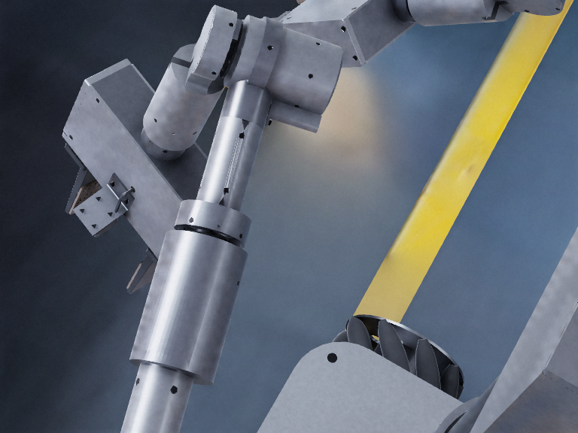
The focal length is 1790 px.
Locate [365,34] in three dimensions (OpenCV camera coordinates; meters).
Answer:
(0.062, -0.149, 1.459)

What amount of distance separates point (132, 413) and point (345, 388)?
3.218ft

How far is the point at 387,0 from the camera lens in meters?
1.48

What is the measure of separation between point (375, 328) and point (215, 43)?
3.810 ft

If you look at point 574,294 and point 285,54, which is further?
point 285,54

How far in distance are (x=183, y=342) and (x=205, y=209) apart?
0.308ft

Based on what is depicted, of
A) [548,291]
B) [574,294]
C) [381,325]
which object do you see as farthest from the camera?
[381,325]

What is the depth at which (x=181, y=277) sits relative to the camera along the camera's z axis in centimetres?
120.5

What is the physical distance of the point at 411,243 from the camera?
8.391ft

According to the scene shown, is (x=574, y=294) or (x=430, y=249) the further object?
(x=430, y=249)

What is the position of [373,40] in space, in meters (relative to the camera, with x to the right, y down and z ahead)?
(0.069, -0.144, 1.466)

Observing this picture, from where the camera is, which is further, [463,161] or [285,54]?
[463,161]

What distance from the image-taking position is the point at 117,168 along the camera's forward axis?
1403 mm

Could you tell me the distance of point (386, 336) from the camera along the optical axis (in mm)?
2303

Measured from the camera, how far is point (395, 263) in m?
2.54

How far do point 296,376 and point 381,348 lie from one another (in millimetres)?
186

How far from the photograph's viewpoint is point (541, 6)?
4.578 ft

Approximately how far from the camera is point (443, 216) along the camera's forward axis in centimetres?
258.1

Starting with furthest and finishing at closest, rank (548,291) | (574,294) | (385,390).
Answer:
(385,390) > (548,291) > (574,294)

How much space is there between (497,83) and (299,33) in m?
1.44

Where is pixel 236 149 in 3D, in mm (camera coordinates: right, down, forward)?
(-36, -47, 1241)

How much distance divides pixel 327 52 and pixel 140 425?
293mm

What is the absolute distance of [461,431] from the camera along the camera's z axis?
148.1 centimetres
